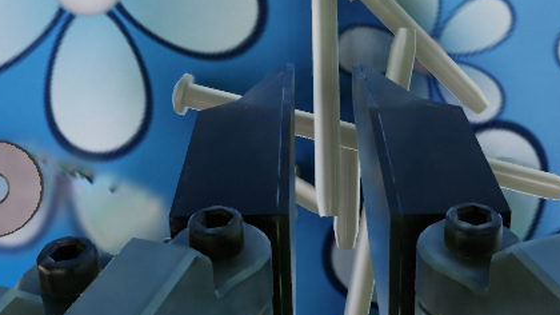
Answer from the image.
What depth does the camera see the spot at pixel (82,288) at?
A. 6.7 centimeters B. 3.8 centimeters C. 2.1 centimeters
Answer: A. 6.7 centimeters
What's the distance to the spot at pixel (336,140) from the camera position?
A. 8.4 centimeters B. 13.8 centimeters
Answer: B. 13.8 centimeters
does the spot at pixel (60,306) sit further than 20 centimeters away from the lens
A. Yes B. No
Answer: B. No
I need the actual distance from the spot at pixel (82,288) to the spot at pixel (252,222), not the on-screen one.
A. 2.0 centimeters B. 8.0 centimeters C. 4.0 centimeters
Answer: A. 2.0 centimeters
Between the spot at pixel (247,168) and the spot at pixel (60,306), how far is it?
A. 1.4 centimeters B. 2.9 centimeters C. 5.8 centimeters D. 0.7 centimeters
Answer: B. 2.9 centimeters
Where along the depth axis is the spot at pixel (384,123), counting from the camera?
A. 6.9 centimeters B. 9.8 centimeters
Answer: B. 9.8 centimeters
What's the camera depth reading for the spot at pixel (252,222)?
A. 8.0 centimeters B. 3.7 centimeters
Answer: A. 8.0 centimeters
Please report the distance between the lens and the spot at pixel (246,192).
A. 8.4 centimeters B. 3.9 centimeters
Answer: A. 8.4 centimeters
